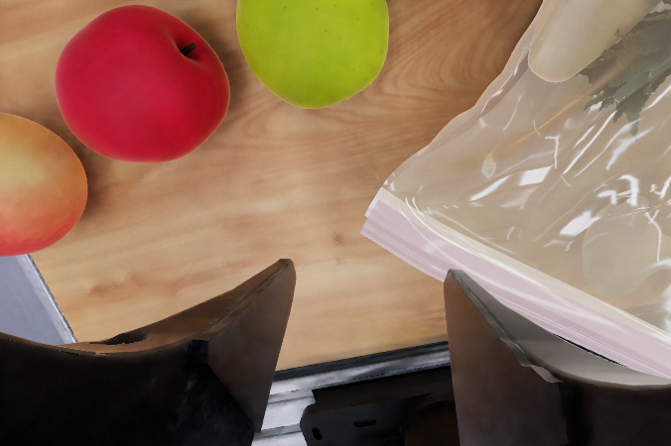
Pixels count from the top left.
side-to-side offset of the spot at [309, 210] from fingertips
Measure in millimeters. Use signs: + is right.
-45

side-to-side offset of the red fruit from fingertips
Measure in millimeters. Positive means right.
-106

side-to-side offset of the spot at [36, 269] from fingertips
Measure in millimeters. Count right as positive.
-283

side-to-side offset of the spot at [83, 214] from fingertips
Measure in millimeters. Positive means right.
-193

